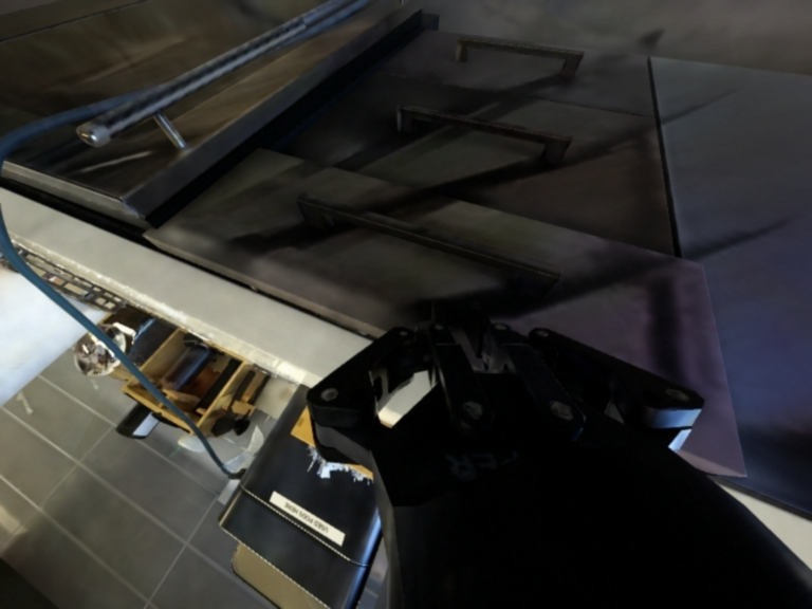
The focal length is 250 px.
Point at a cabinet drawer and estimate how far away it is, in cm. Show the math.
Location: (558, 67)
Edges: (405, 47), (650, 87)
Size in the image = √((650 − 405)² + (87 − 47)²) = 248 px
Real size ≈ 45.0 cm
Distance = focal length × real size / size in the image = 250 × 45.0 / 248 = 45.4 cm
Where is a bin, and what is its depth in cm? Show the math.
Location: (266, 540)
Edges: (216, 521), (358, 604)
Size in the image = √((358 − 216)² + (604 − 521)²) = 164 px
Real size ≈ 22.6 cm
Distance = focal length × real size / size in the image = 250 × 22.6 / 164 = 34.5 cm
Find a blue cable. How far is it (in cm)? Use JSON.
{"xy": [37, 281], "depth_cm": 25.6}
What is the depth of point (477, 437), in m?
0.07
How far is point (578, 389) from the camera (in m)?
0.11
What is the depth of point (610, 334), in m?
0.17
